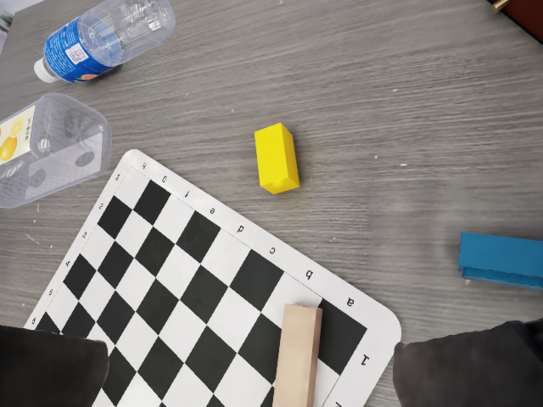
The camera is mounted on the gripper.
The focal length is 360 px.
| the yellow block near (278, 152) observed depth | 29.0 centimetres |
| depth of the spot at pixel (250, 406) | 26.8 centimetres |
| d(the tan wooden block near (289, 381), the clear bottle near (63, 59)) | 43.2 centimetres |
| Distance (the spot at pixel (344, 18), the spot at pixel (250, 406)) | 33.4 centimetres |
| estimated 3D distance, the yellow block near (278, 152) to the blue block near (508, 260) | 17.0 centimetres |
| the tan wooden block near (289, 381) vs the blue block near (508, 260) closest | The blue block |
